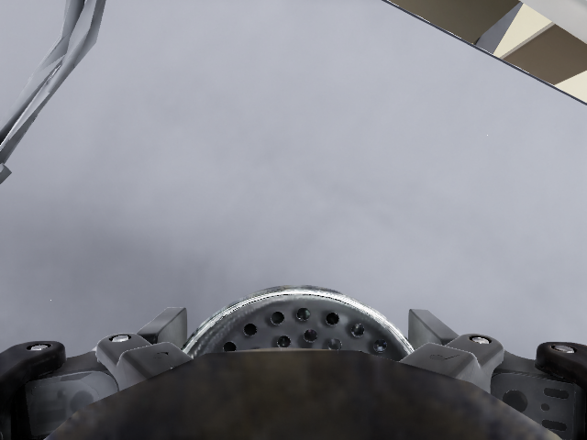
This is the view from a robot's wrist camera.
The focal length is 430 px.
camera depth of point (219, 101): 23.7 cm.
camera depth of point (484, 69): 24.1 cm.
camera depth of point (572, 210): 24.5 cm.
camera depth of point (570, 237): 24.5 cm.
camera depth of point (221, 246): 23.9 cm.
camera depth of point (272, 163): 23.9 cm.
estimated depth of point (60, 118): 23.5 cm.
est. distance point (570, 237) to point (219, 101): 21.4 cm.
